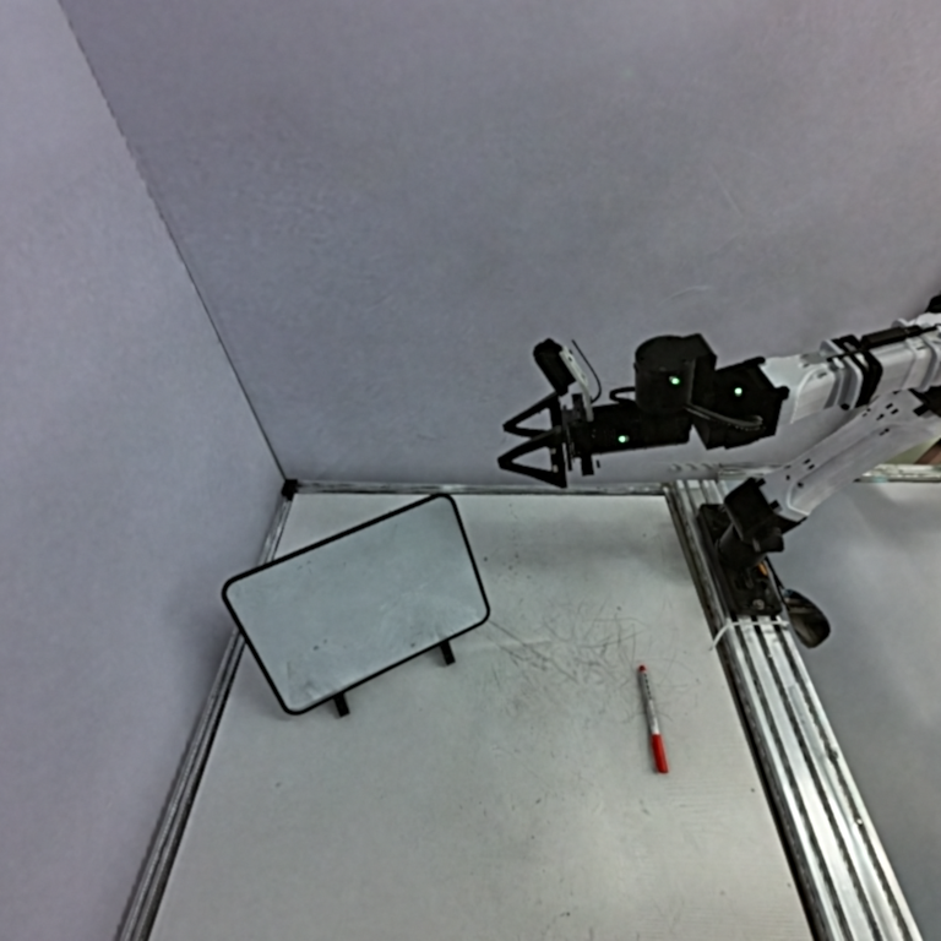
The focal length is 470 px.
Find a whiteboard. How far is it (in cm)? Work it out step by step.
Location: (377, 591)
Edges: (251, 653), (469, 545)
Span in the image = sqrt((469 - 251)**2 + (653 - 545)**2) = 243 px
Real span ~ 30.2 cm
Depth = focal length * real span / span in the image = 470 * 30.2 / 243 = 58.4 cm
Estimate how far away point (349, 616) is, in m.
0.614
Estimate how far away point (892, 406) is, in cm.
54.4
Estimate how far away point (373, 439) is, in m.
0.853
